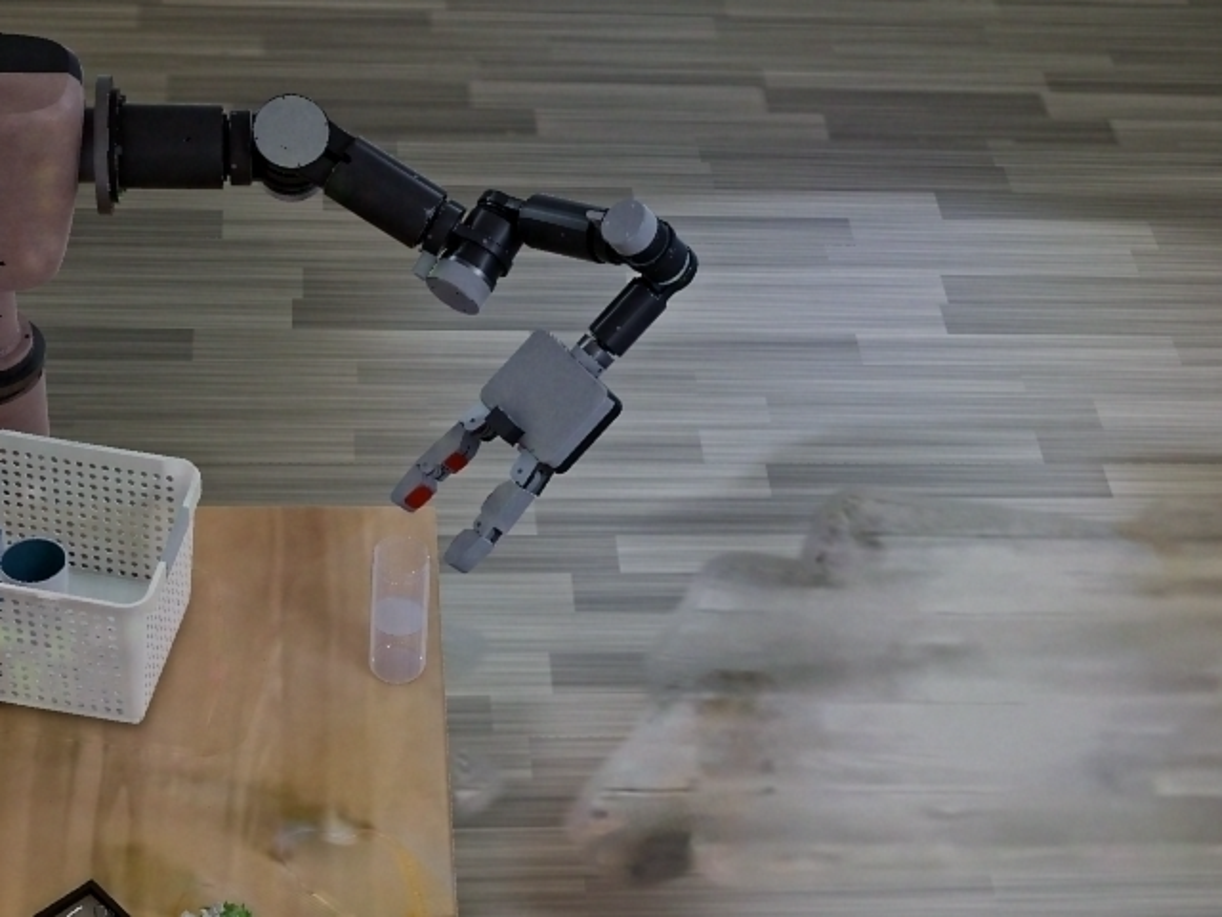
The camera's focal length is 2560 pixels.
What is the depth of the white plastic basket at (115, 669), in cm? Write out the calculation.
Real size ≈ 31.7 cm
Edges: (74, 714), (101, 447)
Size in pixels = √((101 - 74)² + (714 - 447)²) = 268 px
Depth = focal length · real size / size in pixels = 2560 · 31.7 / 268 = 302.8 cm
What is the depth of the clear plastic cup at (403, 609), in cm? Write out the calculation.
Real size ≈ 6.9 cm
Edges: (370, 608), (429, 610)
Size in pixels = √((429 - 370)² + (610 - 608)²) = 59 px
Depth = focal length · real size / size in pixels = 2560 · 6.9 / 59 = 299.4 cm
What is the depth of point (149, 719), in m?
3.008
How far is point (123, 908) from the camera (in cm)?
280.1
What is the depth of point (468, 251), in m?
3.012
